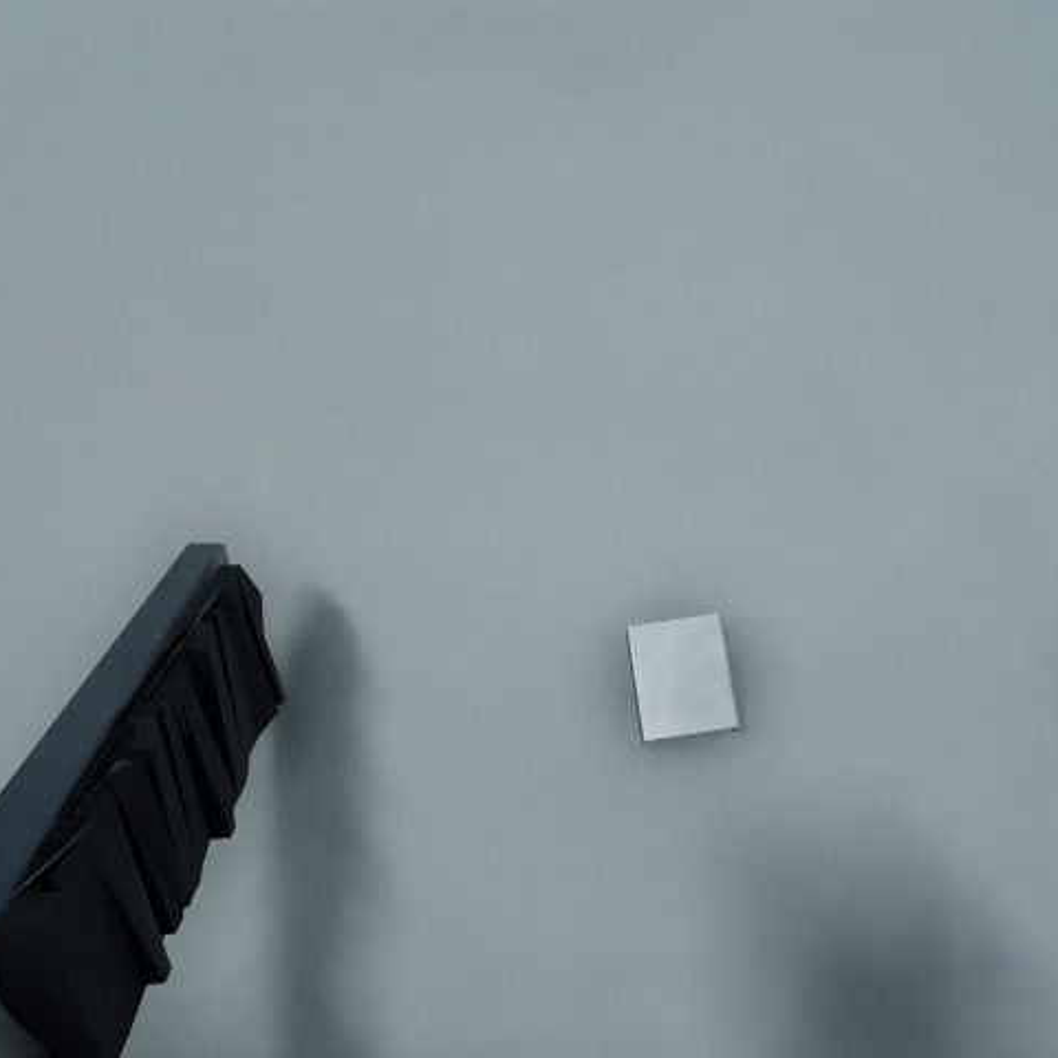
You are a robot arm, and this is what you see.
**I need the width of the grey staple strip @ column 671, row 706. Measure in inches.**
0.5in

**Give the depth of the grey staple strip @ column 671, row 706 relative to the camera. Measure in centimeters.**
12.7cm

